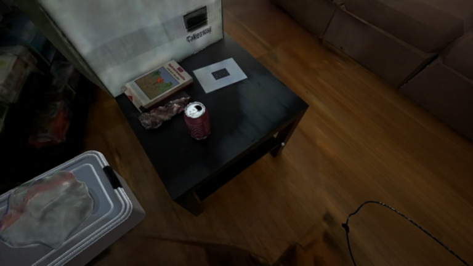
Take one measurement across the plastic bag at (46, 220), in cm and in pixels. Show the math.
Actual size ≈ 21.8 cm
Edge pixels: (45, 246), (48, 176)
Size in the image = √((48 - 45)² + (246 - 176)²) = 70 px
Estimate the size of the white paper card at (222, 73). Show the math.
Actual size ≈ 17.7 cm
Edge pixels: (199, 82), (239, 67)
Size in the image = √((239 - 199)² + (82 - 67)²) = 43 px
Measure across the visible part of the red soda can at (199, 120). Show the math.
Actual size ≈ 6.1 cm
Edge pixels: (186, 122), (208, 119)
Size in the image = √((208 - 186)² + (122 - 119)²) = 22 px
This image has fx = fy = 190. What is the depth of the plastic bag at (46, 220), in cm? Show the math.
Distance from the camera = focal length × actual size / size in the image = 190 × 21.8 / 70 = 59.2 cm
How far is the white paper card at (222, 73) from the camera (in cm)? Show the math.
Distance from the camera = focal length × actual size / size in the image = 190 × 17.7 / 43 = 78.2 cm
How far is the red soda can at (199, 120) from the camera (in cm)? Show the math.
Distance from the camera = focal length × actual size / size in the image = 190 × 6.1 / 22 = 52.7 cm
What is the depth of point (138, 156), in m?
1.05
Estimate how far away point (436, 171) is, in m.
1.07
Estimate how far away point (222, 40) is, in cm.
85.5
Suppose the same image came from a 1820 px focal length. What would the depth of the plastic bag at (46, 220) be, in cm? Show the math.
Distance from the camera = focal length × actual size / size in the image = 1820 × 21.8 / 70 = 566.8 cm
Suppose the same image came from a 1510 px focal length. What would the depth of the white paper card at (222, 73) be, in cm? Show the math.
Distance from the camera = focal length × actual size / size in the image = 1510 × 17.7 / 43 = 621.6 cm
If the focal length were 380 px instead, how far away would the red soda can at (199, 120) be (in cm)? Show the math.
Distance from the camera = focal length × actual size / size in the image = 380 × 6.1 / 22 = 105.4 cm
